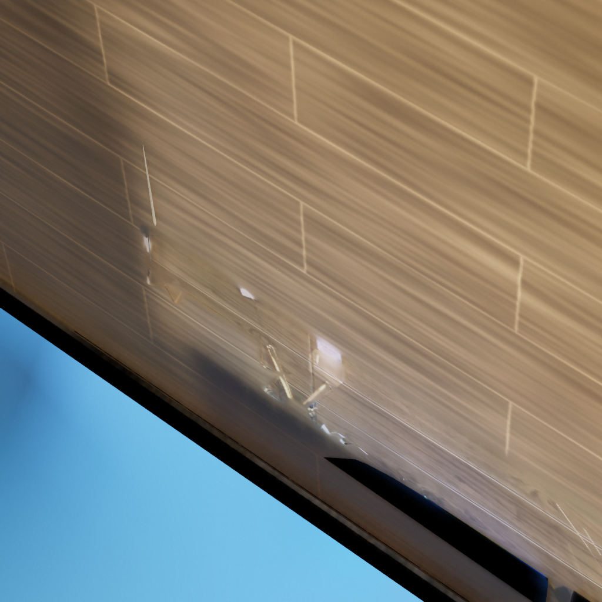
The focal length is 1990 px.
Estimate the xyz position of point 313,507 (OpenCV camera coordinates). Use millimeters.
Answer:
(26, 437, 4201)

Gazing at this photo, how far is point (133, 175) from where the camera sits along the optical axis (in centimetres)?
376.6

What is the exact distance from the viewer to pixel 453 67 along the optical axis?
285.7 cm

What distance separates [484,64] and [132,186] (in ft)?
3.798

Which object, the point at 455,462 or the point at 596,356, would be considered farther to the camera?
the point at 455,462

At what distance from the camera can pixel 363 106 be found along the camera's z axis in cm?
308.2

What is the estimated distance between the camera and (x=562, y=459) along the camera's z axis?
11.118 ft

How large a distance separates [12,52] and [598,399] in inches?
52.66

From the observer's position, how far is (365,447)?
3870 millimetres

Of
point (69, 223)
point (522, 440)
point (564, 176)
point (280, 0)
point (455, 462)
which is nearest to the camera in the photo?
point (564, 176)

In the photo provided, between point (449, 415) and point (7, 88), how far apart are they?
3.594 feet

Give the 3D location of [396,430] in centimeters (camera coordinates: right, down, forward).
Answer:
(18.0, 24.4, 373.4)

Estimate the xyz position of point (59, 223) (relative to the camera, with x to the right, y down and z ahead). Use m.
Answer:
(-0.505, -0.161, 4.144)

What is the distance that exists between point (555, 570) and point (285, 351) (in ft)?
2.164

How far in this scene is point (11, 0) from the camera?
11.912ft

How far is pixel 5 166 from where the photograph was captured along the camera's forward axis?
4135 mm

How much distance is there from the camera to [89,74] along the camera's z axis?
142.41 inches

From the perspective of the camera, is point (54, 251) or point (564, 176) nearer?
point (564, 176)

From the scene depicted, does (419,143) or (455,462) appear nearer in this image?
(419,143)

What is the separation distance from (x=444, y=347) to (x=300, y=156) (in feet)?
1.370

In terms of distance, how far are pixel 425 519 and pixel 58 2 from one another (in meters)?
1.232

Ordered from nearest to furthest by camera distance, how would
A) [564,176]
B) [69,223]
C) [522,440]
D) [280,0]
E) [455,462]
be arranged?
[564,176] → [280,0] → [522,440] → [455,462] → [69,223]

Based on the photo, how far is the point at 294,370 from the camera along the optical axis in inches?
151.79
